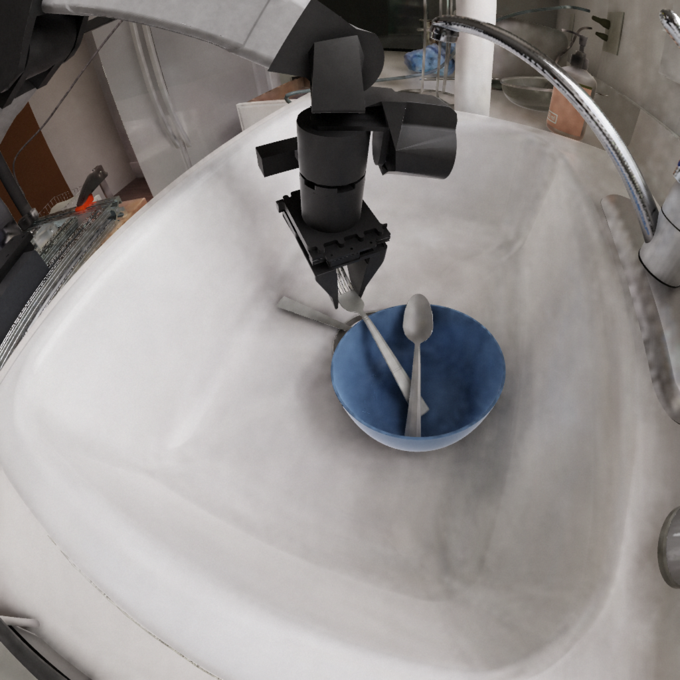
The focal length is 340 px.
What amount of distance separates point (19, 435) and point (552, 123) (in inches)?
28.00

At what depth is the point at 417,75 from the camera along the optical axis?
559 mm

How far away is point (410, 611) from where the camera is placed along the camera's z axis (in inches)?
6.54

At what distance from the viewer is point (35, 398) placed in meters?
0.178

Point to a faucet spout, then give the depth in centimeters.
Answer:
(611, 137), 15.3 centimeters

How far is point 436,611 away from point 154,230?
388 mm

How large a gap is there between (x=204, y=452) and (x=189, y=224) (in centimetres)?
24.5

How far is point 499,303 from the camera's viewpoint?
0.426 metres

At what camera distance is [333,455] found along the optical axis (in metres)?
0.340

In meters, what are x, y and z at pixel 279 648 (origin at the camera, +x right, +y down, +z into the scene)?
(-0.023, 0.117, 0.090)

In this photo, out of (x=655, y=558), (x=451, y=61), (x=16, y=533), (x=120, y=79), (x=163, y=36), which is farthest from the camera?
(x=120, y=79)

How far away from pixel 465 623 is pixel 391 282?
0.418 meters

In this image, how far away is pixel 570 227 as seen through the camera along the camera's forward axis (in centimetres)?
27.3

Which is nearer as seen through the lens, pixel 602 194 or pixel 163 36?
pixel 602 194

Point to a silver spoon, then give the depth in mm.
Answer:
(414, 316), 368 mm

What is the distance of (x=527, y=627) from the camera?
0.108m

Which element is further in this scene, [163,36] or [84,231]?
[163,36]

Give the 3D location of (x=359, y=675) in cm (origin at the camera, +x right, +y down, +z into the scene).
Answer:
(0.7, 12.4, 8.2)

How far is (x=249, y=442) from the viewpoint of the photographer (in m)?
0.353

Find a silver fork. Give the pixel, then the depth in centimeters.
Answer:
(350, 301), 37.3 centimeters
